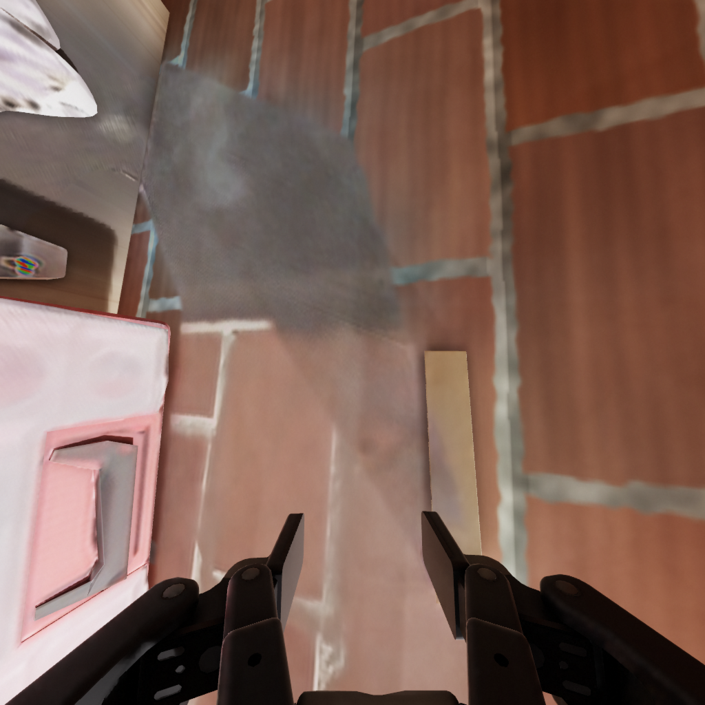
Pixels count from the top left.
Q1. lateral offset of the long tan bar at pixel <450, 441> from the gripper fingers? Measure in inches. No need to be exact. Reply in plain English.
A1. 3 inches to the right or so.

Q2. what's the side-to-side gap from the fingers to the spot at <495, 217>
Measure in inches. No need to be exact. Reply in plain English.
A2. Just about 5 inches to the right.

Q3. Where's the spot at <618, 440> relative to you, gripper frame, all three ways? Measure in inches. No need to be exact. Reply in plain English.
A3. It needs 7 inches to the right, 1 inch up and 2 inches forward.

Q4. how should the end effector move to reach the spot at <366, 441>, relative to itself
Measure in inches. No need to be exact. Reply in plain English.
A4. I'd say 0 inches to the right, 1 inch up and 5 inches forward.

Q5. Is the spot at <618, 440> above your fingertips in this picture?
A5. Yes.

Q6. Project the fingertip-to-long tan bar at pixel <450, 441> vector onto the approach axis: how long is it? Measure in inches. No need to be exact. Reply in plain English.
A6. Roughly 3 inches ahead of the tips.

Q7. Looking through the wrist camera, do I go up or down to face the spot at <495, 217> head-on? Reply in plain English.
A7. Nudge it up.

